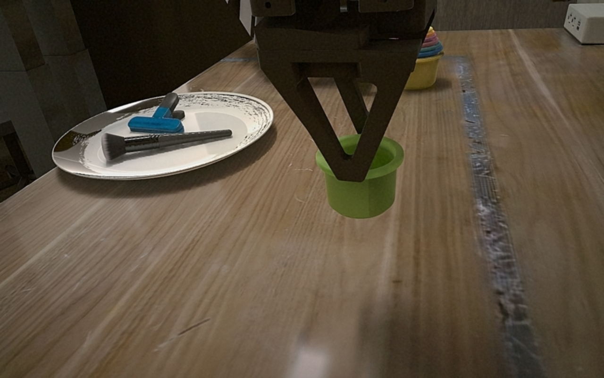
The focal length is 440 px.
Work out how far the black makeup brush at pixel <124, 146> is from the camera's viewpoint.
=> 49.9 cm
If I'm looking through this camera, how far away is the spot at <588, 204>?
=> 36.4 cm
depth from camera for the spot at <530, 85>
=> 61.9 cm
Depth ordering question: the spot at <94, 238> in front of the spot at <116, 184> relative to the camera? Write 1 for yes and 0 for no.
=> 1
